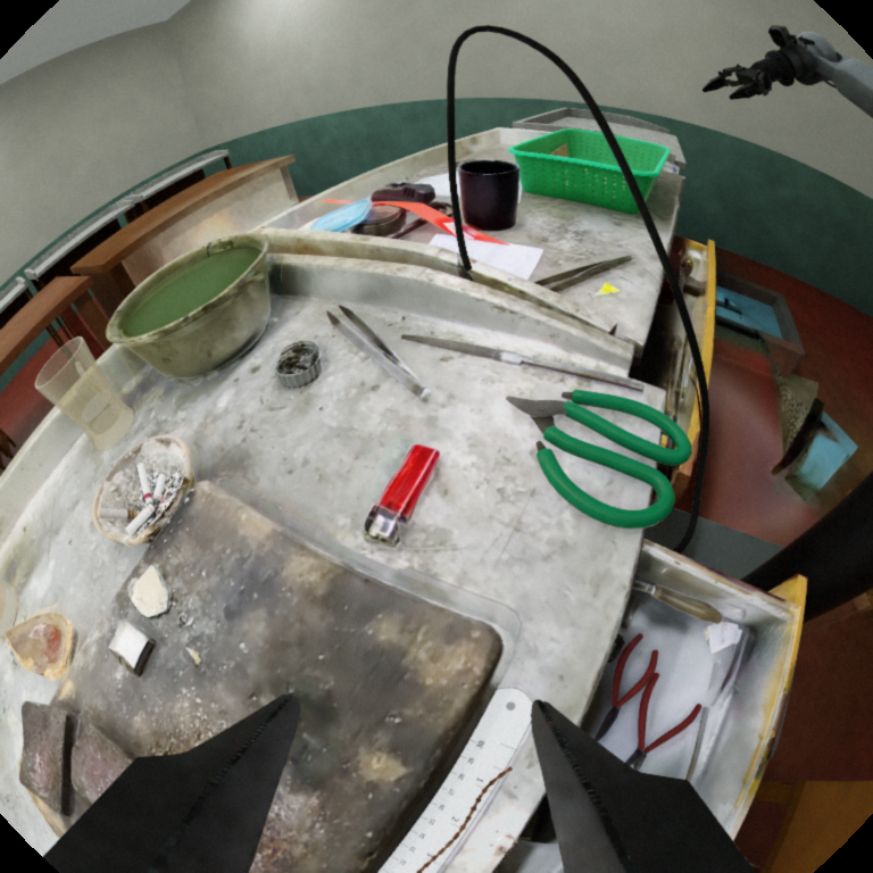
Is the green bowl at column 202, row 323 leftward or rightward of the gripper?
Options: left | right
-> left
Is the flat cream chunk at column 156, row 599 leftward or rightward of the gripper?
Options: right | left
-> left
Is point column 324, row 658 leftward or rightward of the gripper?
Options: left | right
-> left
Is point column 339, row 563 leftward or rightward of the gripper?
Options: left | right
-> left
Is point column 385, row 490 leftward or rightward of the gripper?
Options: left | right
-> left
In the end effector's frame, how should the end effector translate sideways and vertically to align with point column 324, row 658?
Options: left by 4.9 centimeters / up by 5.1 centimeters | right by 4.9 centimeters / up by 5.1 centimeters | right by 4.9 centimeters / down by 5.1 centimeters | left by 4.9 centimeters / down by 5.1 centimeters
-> left by 4.9 centimeters / down by 5.1 centimeters
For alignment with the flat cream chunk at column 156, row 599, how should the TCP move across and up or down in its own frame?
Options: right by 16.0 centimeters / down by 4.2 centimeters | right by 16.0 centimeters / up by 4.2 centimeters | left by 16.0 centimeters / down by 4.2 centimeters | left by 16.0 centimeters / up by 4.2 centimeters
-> left by 16.0 centimeters / down by 4.2 centimeters
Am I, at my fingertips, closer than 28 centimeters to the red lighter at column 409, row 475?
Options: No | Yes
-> Yes
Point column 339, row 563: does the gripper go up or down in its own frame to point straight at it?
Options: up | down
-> down
